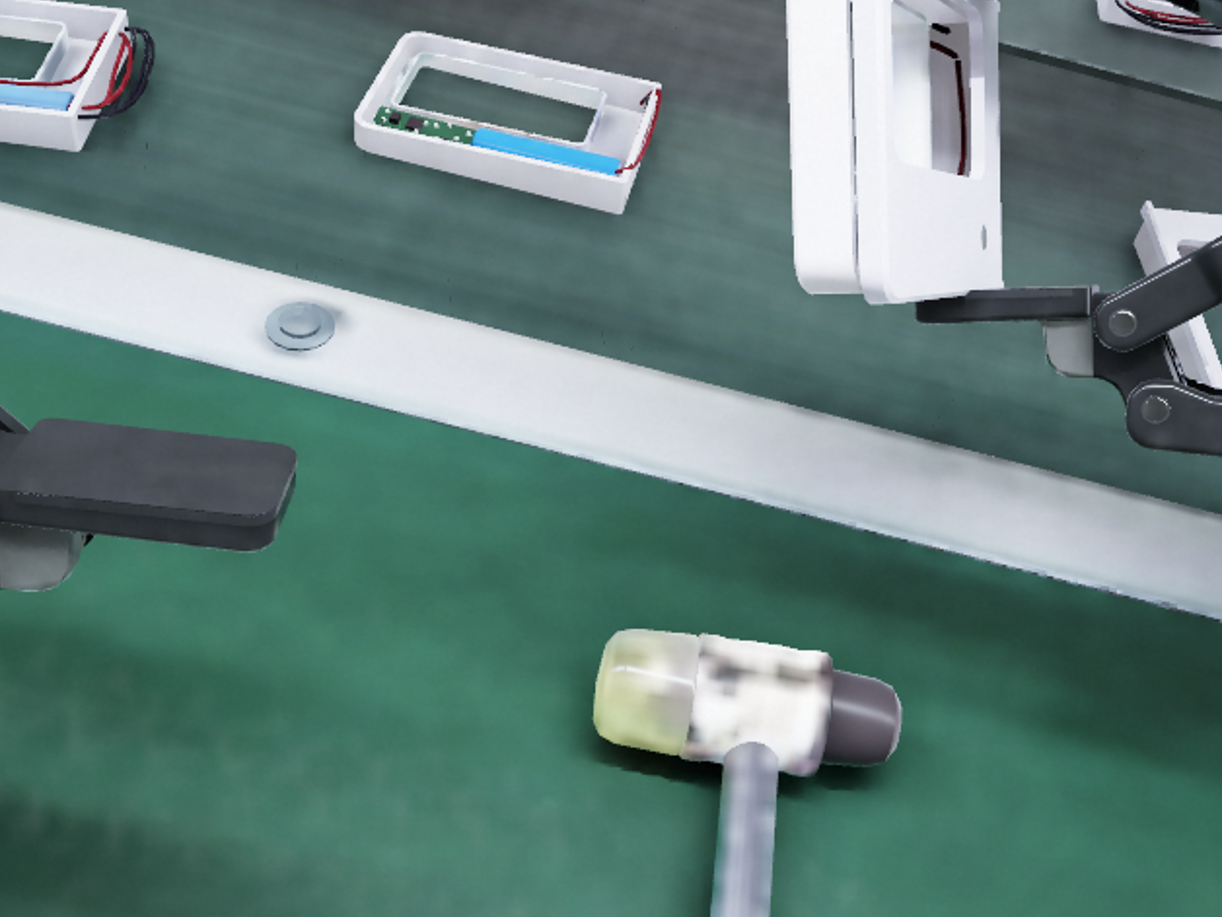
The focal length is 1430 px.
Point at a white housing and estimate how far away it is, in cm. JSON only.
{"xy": [444, 146], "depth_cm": 48.8}
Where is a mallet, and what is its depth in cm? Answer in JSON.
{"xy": [740, 729], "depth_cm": 33.7}
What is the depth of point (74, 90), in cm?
48.3
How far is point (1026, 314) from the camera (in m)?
0.300
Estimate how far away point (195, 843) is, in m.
0.318
